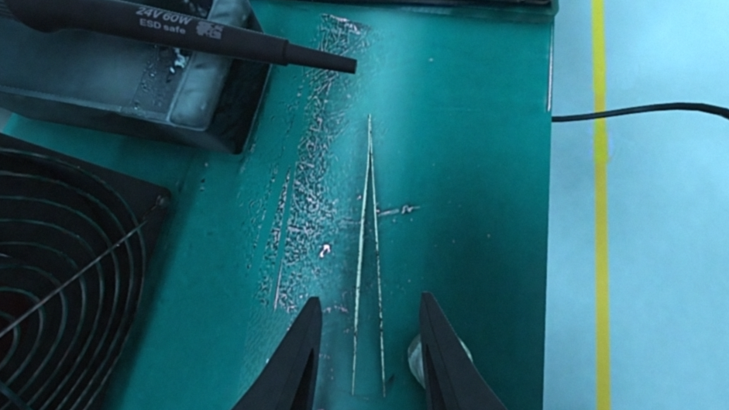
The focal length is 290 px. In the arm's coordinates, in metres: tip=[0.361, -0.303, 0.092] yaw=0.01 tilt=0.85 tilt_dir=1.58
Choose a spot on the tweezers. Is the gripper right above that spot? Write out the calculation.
Tweezers: at (378, 266)
Going straight down, the gripper lands at: (371, 291)
Error right in the image ≈ 0.003 m
Error up in the image ≈ 0.012 m
Image right, in the arm's axes = (cos(yaw), sin(yaw)) = (cos(0.01), sin(0.01)) = (1.000, 0.010)
Image up, in the arm's axes = (-sin(yaw), cos(yaw)) = (-0.010, 1.000)
Move = error right · image right + error up · image up = 0.003 · (1.000, 0.010) + 0.012 · (-0.010, 1.000) = (0.003, 0.012) m
Goal = tip + move = (0.361, -0.303) + (0.003, 0.012) = (0.364, -0.291) m
Distance to move = √(0.003² + 0.012²) = 0.012 m
Lined up (within 0.02 m)? 0.012 < 0.02, so yes
